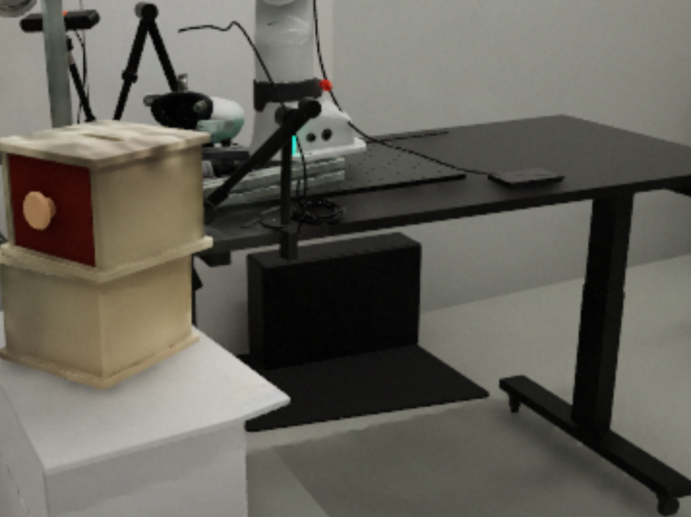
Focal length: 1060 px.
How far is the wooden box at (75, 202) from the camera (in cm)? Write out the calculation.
Real size ≈ 20.6 cm
Endpoints: (5, 209), (203, 192)
Size in the image = √((203 - 5)² + (209 - 192)²) = 199 px
Distance = focal length × real size / size in the image = 1060 × 20.6 / 199 = 109.7 cm
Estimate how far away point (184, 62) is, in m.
2.871
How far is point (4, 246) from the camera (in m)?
1.119
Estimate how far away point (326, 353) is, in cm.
311.5
